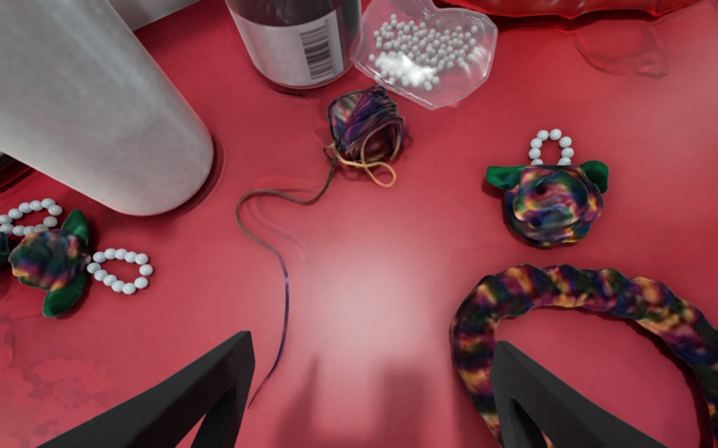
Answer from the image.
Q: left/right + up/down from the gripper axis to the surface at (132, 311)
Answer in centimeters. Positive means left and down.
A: +14.6, +6.1
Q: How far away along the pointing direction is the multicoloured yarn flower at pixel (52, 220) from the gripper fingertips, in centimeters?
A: 12.3
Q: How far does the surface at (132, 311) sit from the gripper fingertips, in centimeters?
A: 18.1
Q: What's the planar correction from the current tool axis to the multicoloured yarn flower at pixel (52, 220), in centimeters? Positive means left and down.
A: +21.0, +1.7
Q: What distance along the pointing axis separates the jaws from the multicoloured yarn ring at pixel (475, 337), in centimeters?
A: 6.3
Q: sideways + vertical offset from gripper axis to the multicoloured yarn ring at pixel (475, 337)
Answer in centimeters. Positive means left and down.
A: -5.2, +4.9
